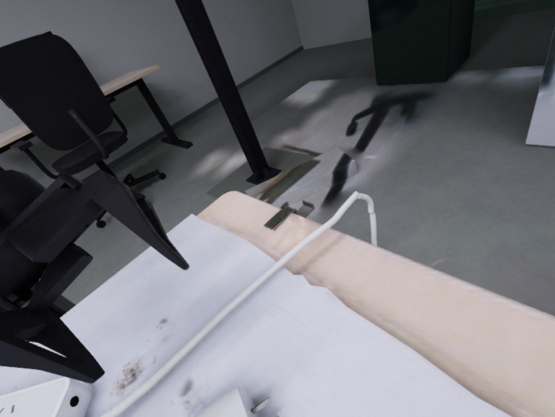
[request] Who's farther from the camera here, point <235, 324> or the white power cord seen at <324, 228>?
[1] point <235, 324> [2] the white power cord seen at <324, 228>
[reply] [2]
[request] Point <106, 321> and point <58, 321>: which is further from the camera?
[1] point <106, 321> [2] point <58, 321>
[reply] [1]
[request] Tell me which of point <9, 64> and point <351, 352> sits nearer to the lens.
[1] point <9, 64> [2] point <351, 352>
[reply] [2]
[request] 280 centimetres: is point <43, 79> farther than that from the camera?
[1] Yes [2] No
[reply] [2]
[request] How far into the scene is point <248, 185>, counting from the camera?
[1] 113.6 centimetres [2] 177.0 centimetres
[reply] [2]
